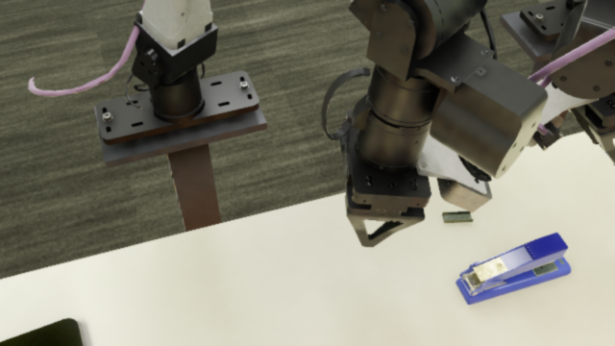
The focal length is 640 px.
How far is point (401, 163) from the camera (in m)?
0.531
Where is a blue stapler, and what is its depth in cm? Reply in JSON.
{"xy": [505, 266], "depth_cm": 67.2}
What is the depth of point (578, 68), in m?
0.506
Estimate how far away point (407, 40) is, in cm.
42.2
